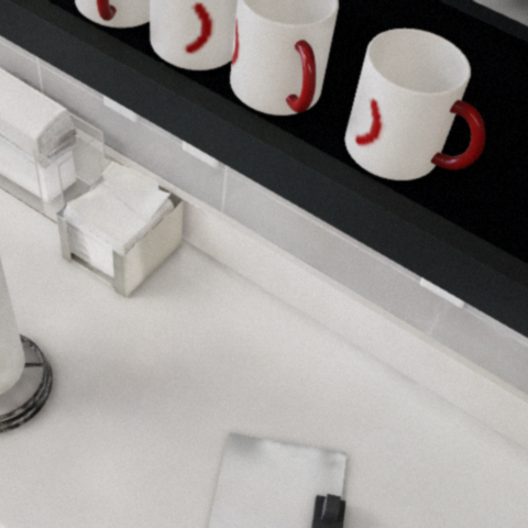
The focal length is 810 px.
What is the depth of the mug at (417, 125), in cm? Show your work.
True size ≈ 11.8 cm
Edge pixels: (404, 180), (440, 36)
Size in the image = √((440 − 404)² + (180 − 36)²) = 148 px
Depth = focal length × true size ÷ size in the image = 810 × 11.8 ÷ 148 = 64.6 cm
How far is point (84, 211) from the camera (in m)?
1.29
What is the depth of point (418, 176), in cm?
67.5
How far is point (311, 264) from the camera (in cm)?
131.1
